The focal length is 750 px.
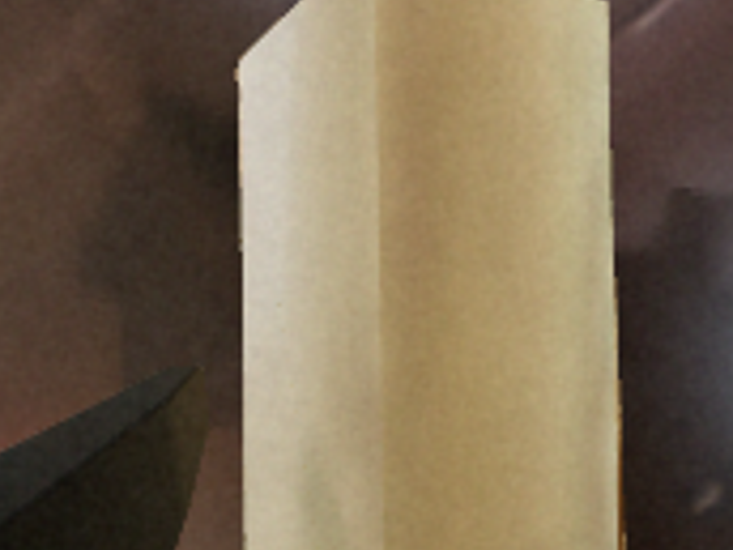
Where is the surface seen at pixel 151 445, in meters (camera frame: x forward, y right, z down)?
(0.090, -0.024, 0.019)

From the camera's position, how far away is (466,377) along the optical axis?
0.319ft

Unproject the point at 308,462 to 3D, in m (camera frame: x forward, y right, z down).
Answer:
(0.122, -0.008, 0.030)

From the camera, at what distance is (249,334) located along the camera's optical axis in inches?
6.41

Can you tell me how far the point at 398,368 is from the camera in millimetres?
93

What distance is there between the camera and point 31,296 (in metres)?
0.248

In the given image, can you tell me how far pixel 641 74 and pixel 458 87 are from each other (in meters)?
0.105

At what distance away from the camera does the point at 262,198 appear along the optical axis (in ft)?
0.493

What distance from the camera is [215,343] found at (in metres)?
0.226

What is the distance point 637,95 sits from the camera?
0.181 m

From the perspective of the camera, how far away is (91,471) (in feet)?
0.254

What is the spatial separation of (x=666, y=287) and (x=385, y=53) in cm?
11.9

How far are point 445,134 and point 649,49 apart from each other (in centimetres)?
11.1

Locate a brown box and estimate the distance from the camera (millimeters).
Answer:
[415, 130], 94 millimeters
